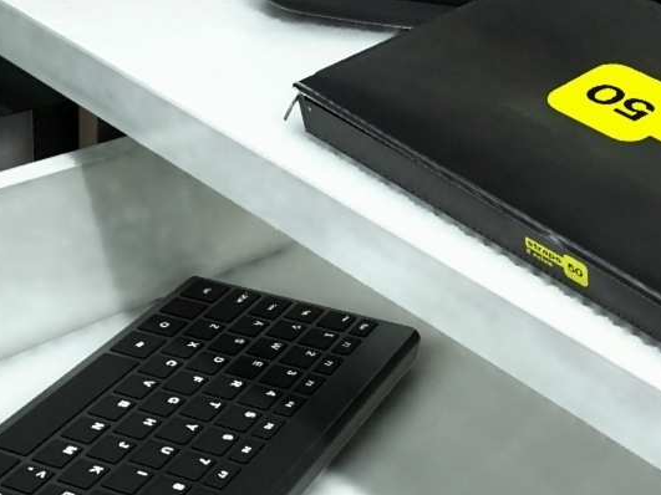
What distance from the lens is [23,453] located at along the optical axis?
1.773 feet

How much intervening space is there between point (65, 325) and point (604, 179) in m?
0.32

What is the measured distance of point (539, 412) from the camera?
0.61m

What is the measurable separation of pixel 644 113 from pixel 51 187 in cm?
28.1

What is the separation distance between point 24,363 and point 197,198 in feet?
0.39

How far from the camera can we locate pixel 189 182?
65.0cm

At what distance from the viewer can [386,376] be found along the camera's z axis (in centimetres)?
59.2

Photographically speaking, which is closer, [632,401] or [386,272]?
[632,401]

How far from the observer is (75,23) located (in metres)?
0.57

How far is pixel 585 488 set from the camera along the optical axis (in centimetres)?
56.2

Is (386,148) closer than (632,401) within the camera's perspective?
No

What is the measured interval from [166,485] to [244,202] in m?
0.12

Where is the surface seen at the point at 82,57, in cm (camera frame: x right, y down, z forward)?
(-10.6, -8.2, 54.8)

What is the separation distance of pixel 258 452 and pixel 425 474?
79 millimetres

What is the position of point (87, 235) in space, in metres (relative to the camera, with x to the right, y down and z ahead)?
(-0.117, -0.006, 0.618)

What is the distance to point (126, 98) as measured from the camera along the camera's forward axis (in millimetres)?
532

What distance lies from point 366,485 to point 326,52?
19.6 centimetres

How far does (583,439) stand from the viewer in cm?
59.2

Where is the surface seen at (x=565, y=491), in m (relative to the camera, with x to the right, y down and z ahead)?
(0.106, 0.111, 0.559)

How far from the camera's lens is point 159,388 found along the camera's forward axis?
582 mm
